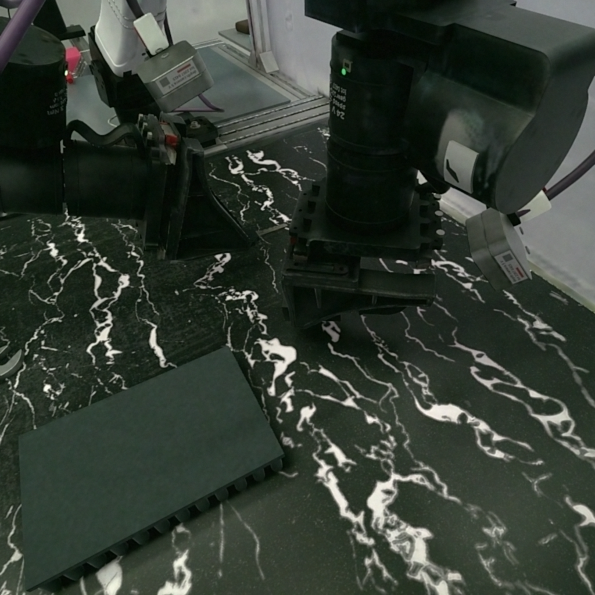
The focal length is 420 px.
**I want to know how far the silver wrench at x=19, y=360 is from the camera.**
about 37.0 centimetres

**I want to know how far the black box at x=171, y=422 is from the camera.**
about 29.8 centimetres

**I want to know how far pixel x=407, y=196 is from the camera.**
about 25.7 centimetres

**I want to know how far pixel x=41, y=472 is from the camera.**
about 27.9 centimetres

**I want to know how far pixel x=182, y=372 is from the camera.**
about 32.8 centimetres

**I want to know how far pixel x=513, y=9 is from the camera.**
about 17.3 centimetres

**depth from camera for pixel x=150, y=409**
about 30.7 centimetres

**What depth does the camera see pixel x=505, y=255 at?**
about 25.7 centimetres

